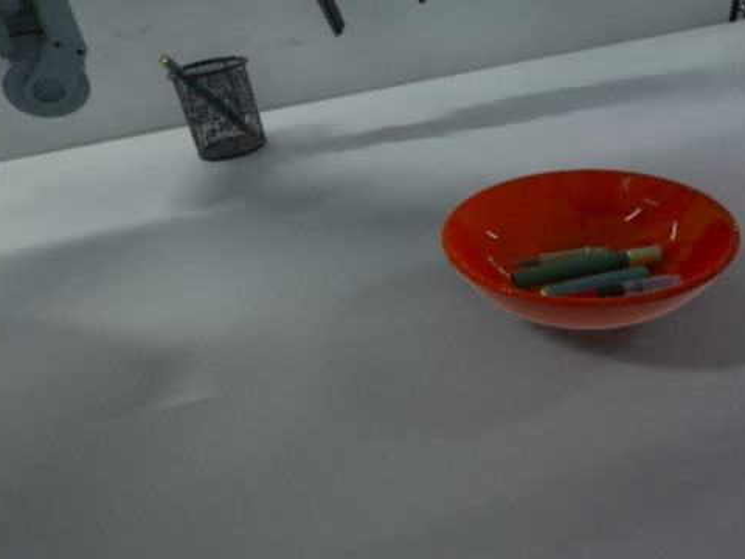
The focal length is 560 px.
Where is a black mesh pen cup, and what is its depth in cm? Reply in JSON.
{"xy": [252, 146], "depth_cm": 68.3}
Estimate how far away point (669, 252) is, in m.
0.322
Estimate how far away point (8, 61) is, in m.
0.452
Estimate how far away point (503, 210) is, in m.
0.368
